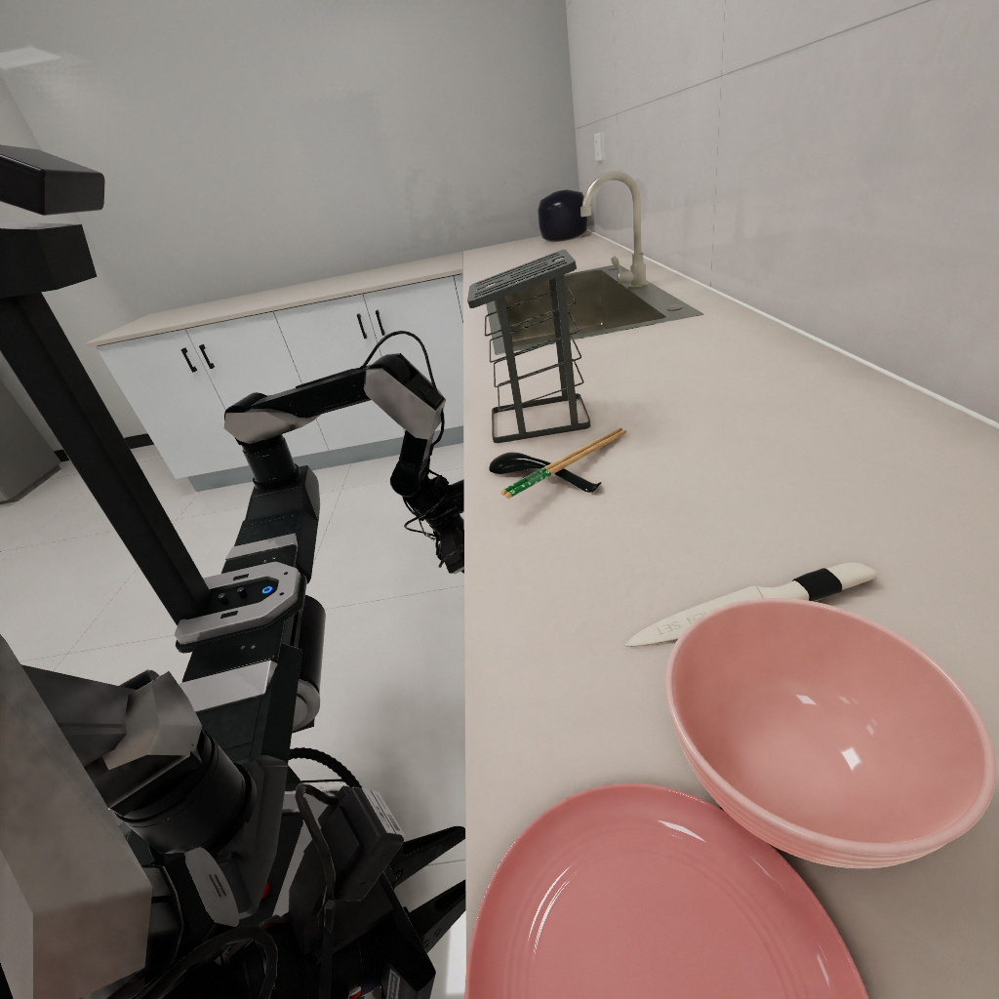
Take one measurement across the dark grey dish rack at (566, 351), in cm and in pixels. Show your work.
Real size ≈ 22.6 cm
Edge pixels: (519, 265), (547, 435)
Size in pixels = √((547 − 519)² + (435 − 265)²) = 172 px
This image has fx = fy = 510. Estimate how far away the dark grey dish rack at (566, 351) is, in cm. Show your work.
Depth = focal length × real size ÷ size in pixels = 510 × 22.6 ÷ 172 = 67.0 cm
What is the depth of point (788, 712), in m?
0.323
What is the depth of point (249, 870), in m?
0.458
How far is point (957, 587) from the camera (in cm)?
39.4
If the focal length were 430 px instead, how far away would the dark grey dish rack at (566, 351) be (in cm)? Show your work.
Depth = focal length × real size ÷ size in pixels = 430 × 22.6 ÷ 172 = 56.5 cm
